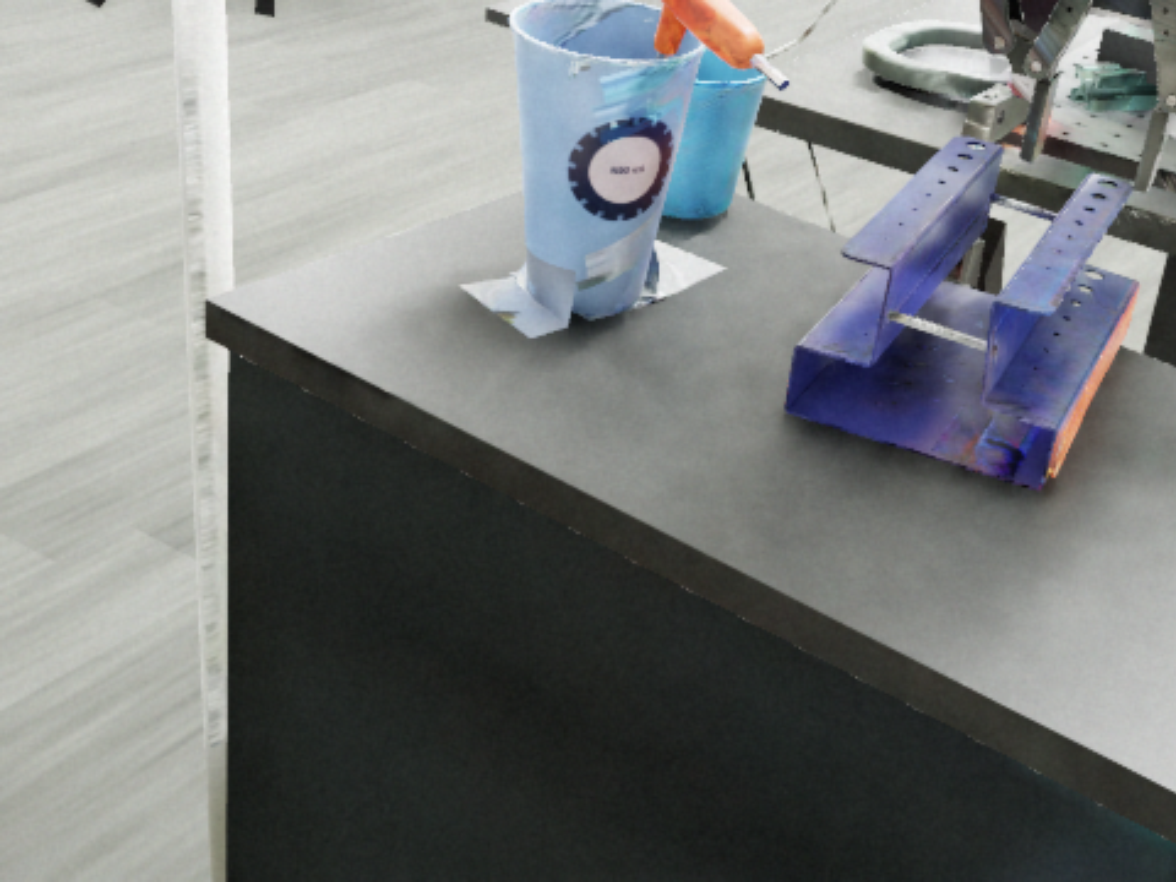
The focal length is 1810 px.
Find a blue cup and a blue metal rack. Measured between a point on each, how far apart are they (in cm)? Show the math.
Blue cup: at (621, 101), depth ≈ 79.9 cm
Blue metal rack: at (964, 410), depth ≈ 83.6 cm
Gap across the image ≈ 20.6 cm
Depth gap = 83.6 - 79.9 = 3.7 cm
Distance = √(gap across the image² + depth gap²) = √(20.6² + 3.7²) = 20.9 cm
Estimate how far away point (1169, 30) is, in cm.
76.1
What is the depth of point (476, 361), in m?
0.81
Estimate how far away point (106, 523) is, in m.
2.35
